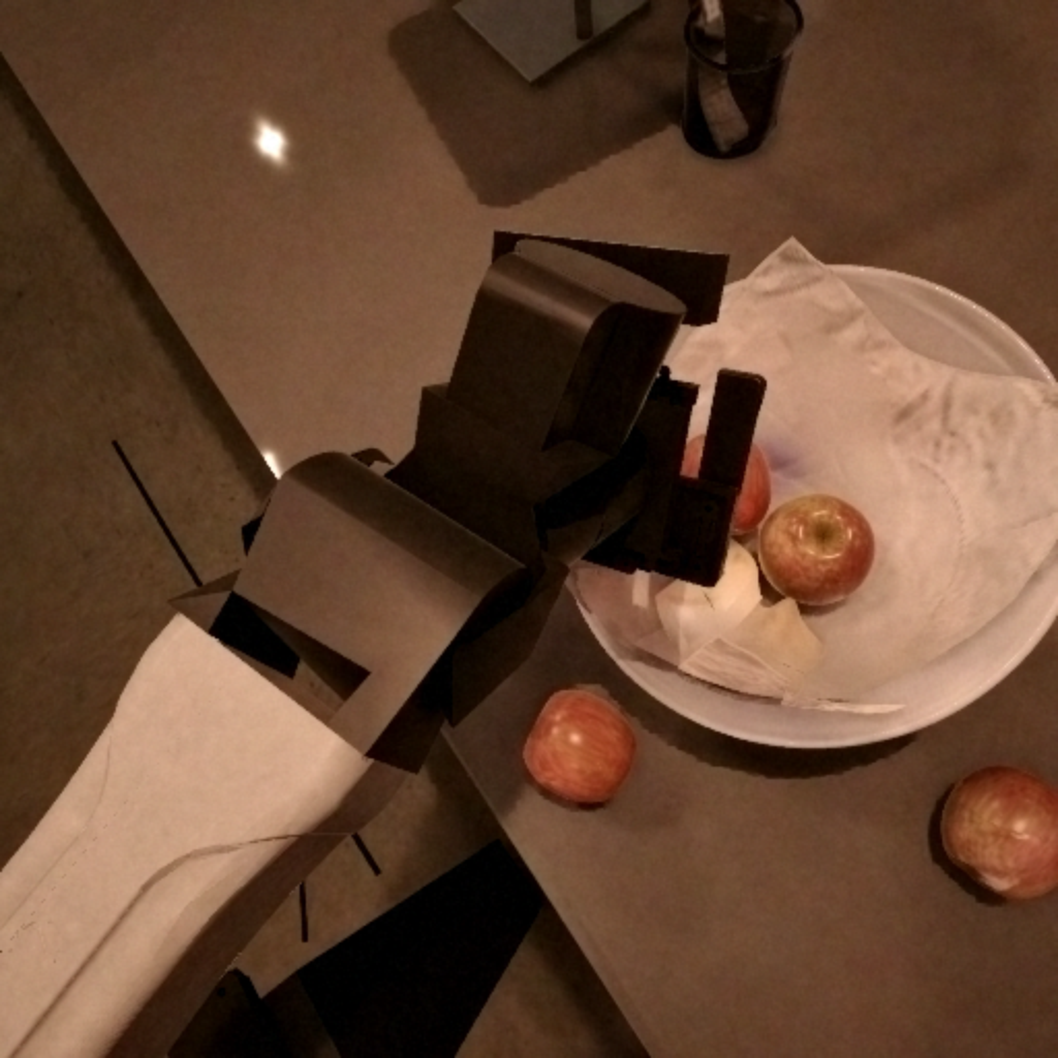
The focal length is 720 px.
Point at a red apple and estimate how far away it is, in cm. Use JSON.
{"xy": [600, 747], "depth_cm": 49.0}
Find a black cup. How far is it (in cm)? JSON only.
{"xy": [751, 102], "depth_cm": 63.8}
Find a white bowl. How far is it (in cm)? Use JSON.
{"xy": [693, 697], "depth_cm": 47.9}
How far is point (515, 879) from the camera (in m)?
1.271
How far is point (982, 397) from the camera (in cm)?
46.0
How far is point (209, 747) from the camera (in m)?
0.166
